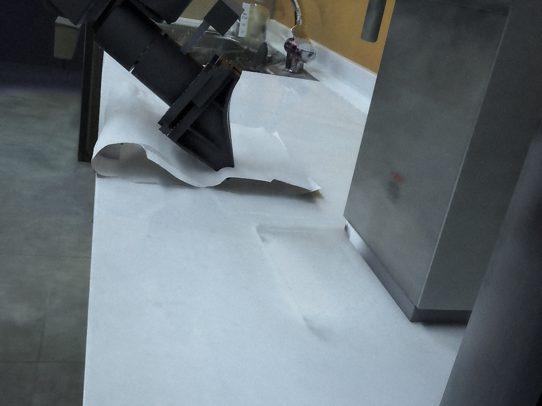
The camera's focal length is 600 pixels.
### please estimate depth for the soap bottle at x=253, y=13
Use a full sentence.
The distance between the camera and the soap bottle at x=253, y=13 comes out to 76.1 inches.

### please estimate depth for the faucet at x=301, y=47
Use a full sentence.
The distance between the camera and the faucet at x=301, y=47 comes out to 59.5 inches.

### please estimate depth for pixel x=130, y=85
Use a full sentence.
The distance between the camera and pixel x=130, y=85 comes out to 31.5 inches.

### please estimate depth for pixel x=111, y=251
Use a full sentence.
The distance between the camera and pixel x=111, y=251 comes out to 19.5 inches.

